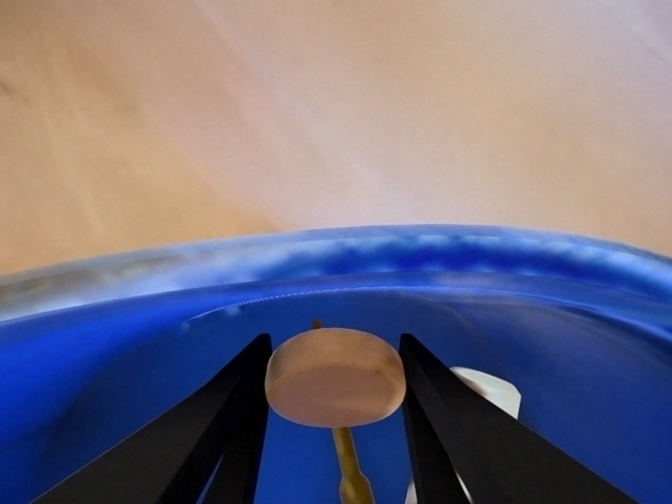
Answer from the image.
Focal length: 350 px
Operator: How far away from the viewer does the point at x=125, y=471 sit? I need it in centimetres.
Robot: 5.0 cm.
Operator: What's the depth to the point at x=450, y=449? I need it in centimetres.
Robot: 6.5 cm.
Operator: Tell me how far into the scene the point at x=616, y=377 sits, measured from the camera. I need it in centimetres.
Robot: 7.9 cm.
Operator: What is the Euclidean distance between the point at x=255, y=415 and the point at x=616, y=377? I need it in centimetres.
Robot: 8.7 cm.
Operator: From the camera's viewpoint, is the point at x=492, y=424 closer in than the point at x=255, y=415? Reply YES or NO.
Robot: YES.
